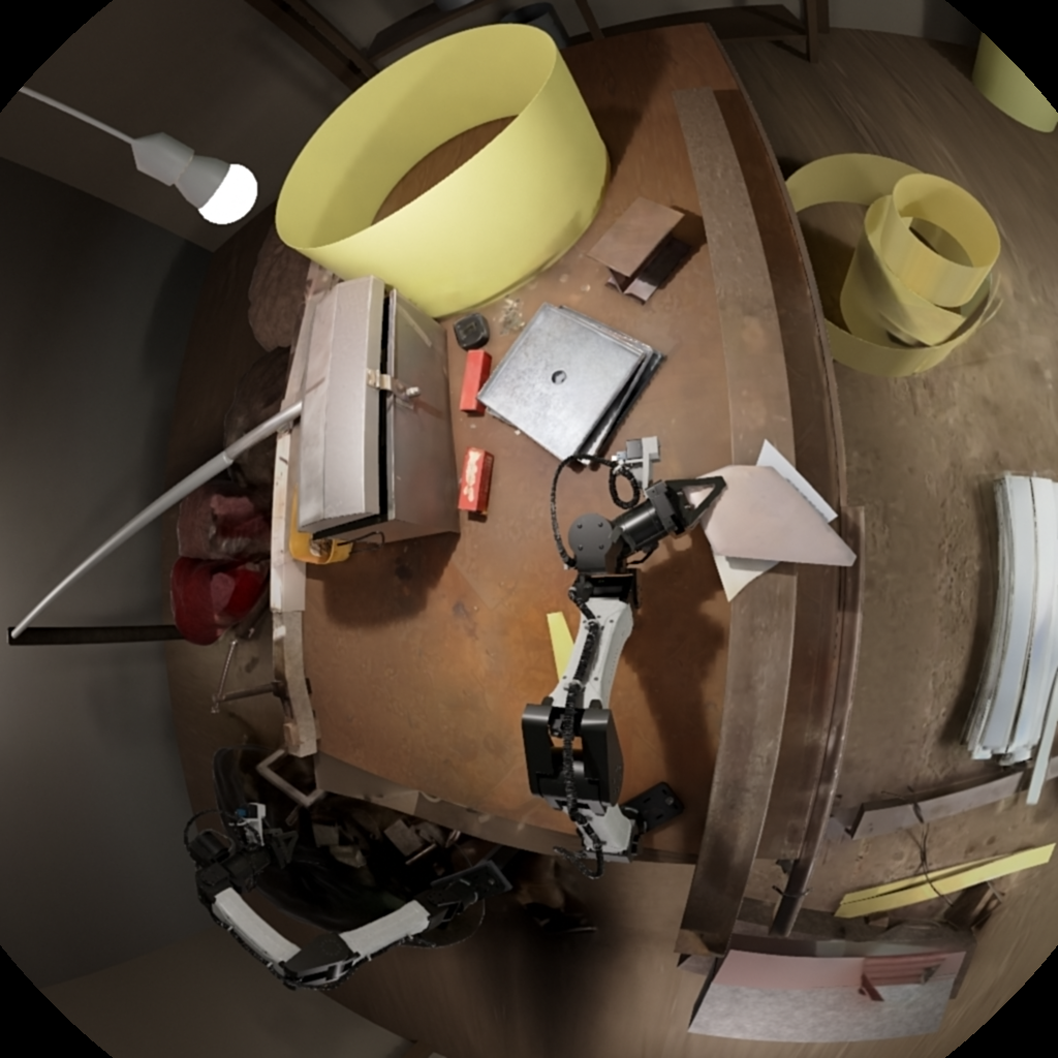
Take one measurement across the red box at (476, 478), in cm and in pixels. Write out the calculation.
True span ~ 11.7 cm
Edges: (472, 512), (480, 449)
Span in pixels = sqrt((480 - 472)**2 + (512 - 449)**2) = 64 px
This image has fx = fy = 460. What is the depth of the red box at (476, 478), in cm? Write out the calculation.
Depth = focal length * true span / span in pixels = 460 * 11.7 / 64 = 84.1 cm
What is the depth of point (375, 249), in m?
0.695
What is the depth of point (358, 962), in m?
0.520
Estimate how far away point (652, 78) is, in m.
0.791
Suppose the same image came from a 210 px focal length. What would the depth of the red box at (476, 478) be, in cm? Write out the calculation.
Depth = focal length * true span / span in pixels = 210 * 11.7 / 64 = 38.4 cm
